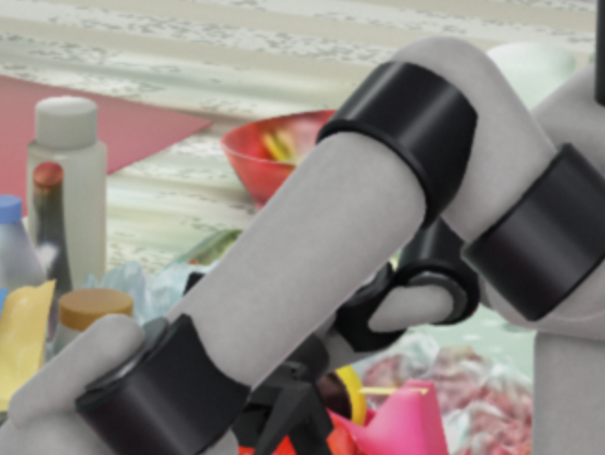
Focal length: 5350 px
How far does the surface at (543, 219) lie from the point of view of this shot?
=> 3.18 m
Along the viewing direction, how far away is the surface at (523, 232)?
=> 3.18 m
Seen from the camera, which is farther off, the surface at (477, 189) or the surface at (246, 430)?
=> the surface at (246, 430)
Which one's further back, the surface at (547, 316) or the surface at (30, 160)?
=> the surface at (30, 160)
